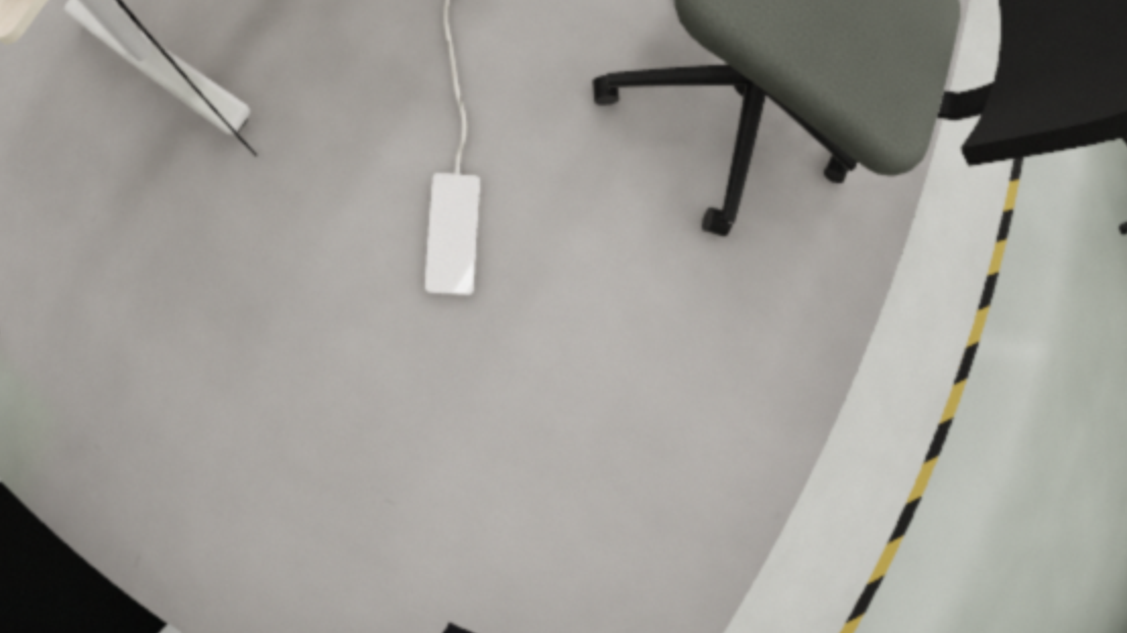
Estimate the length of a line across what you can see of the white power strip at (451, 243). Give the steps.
True span ≈ 22.9 cm
Edges: (448, 293), (457, 167)
Span in pixels = √((457 − 448)² + (293 − 167)²) = 126 px
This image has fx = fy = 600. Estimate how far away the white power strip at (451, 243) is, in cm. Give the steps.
Depth = focal length × true span / span in pixels = 600 × 22.9 / 126 = 109.0 cm
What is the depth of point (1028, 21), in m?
0.731
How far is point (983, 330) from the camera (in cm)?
135.1
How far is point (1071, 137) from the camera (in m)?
0.555
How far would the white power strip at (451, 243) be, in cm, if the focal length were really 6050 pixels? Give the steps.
Depth = focal length × true span / span in pixels = 6050 × 22.9 / 126 = 1099.6 cm
